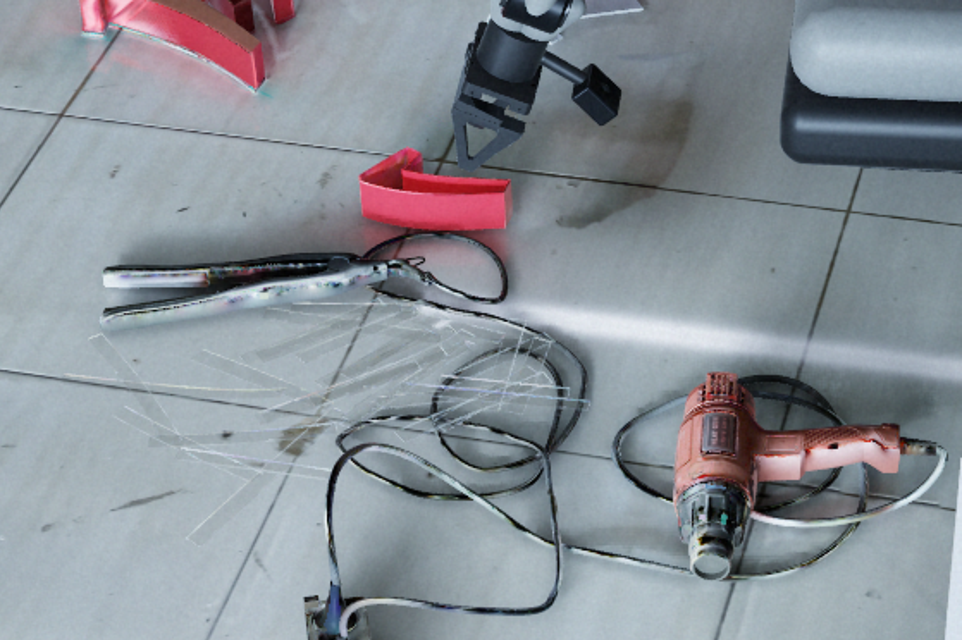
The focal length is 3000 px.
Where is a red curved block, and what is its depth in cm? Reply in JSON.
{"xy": [408, 191], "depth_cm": 279.0}
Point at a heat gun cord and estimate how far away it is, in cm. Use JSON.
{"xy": [863, 503], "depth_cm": 246.6}
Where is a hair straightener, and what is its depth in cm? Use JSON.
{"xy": [326, 283], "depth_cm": 271.6}
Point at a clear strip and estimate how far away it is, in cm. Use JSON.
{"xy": [205, 356], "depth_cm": 267.5}
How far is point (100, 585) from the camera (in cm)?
245.0
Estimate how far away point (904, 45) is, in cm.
267.5
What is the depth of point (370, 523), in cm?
249.1
